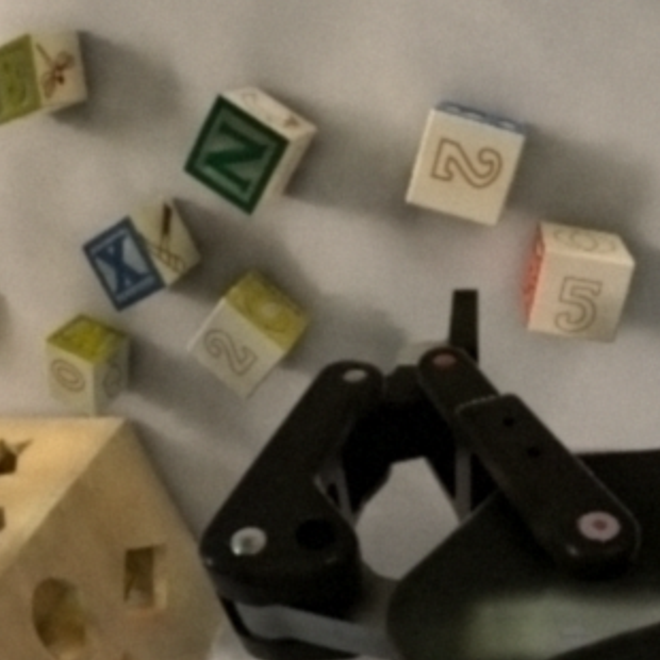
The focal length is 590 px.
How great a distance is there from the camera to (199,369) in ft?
0.88

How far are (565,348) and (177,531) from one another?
228 millimetres

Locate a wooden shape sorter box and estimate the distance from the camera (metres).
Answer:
(56, 492), 0.244 metres

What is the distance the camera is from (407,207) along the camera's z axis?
21.0 cm

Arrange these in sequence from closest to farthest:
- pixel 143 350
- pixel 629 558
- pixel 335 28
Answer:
pixel 629 558, pixel 335 28, pixel 143 350

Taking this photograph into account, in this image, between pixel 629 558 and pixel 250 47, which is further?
pixel 250 47

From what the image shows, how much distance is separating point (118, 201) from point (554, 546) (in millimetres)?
224

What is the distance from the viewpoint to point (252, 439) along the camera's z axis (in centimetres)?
28.0

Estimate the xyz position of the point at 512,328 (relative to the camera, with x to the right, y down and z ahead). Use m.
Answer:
(0.069, 0.000, 0.220)

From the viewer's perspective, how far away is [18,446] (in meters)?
0.30

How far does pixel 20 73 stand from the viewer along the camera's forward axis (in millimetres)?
197

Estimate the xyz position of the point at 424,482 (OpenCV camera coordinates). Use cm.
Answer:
(4.1, 7.0, 26.6)

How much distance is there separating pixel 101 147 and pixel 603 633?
0.24m

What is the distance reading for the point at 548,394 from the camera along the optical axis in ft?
0.75

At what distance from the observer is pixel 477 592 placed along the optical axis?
73mm

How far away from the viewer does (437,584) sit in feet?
0.25

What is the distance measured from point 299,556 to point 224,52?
0.600 ft

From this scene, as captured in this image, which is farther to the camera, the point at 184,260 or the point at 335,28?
the point at 184,260

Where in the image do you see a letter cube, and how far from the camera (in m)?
[450,167], 0.169 m
